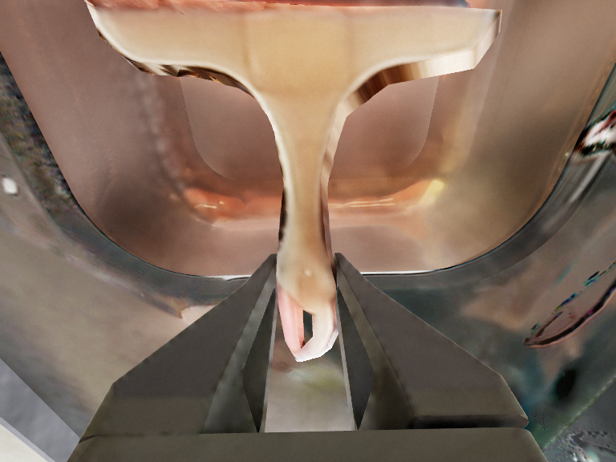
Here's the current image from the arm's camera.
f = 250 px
Which of the spot at (325, 193) and the spot at (452, 323) is at the front, depth-wise?
=> The spot at (325, 193) is nearer the lens.
Which of the spot at (568, 322) and the spot at (319, 188) is at the front, depth-wise?
=> The spot at (319, 188) is nearer the lens.
Which of the spot at (7, 182) and the spot at (551, 120) is at the front, depth-wise?
=> The spot at (7, 182) is nearer the lens.
At what distance from the camera does the spot at (387, 331) appear? Round it.
=> Roughly 2 in.
Using depth, how far is the spot at (325, 193) from the spot at (568, 322)? Round it.
=> approx 9 in
how far is the spot at (551, 120) from the spot at (387, 331) in real life
Round it.
=> Straight line: 8 in.
